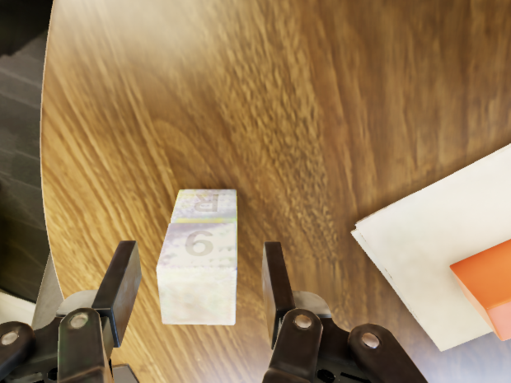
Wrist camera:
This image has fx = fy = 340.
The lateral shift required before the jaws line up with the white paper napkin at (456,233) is 133 mm right.
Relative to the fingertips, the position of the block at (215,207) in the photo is higher.
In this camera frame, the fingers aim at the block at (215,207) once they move up.
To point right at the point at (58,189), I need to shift 76 mm left and 12 mm up.
